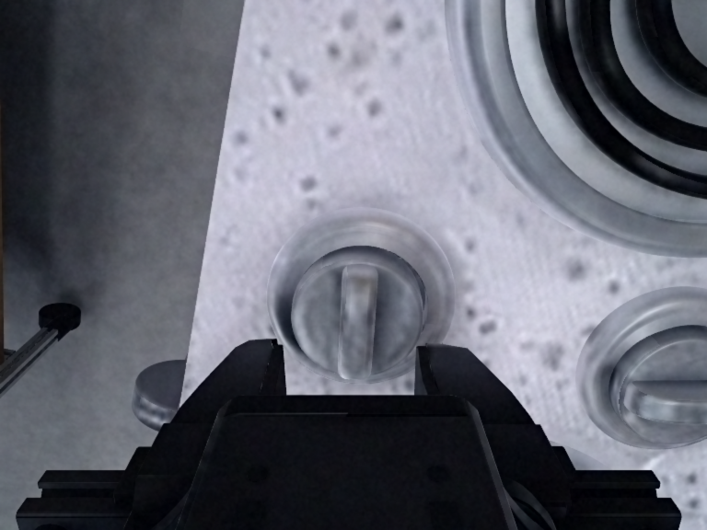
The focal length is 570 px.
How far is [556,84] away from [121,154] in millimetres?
739

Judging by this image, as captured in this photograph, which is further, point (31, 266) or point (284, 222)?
point (31, 266)

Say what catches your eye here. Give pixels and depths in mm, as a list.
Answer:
- stove knob (337, 327): 153 mm

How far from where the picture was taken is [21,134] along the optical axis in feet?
2.487

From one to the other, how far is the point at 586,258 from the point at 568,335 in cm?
2.4

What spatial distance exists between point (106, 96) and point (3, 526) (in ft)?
2.580

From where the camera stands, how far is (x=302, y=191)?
0.153 meters

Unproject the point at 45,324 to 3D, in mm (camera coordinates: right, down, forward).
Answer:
(-431, 83, 800)

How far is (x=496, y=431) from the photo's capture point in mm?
92

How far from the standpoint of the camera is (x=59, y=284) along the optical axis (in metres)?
0.836

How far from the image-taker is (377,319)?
0.498ft

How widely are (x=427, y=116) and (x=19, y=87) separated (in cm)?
76.6

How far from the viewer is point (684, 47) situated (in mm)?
122

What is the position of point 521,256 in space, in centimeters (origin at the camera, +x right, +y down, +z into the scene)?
(4.7, -0.2, 15.9)

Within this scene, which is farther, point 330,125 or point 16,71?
point 16,71

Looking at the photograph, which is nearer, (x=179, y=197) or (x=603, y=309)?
(x=603, y=309)

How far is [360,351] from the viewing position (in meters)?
0.145

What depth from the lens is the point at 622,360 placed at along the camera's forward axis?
0.161 meters
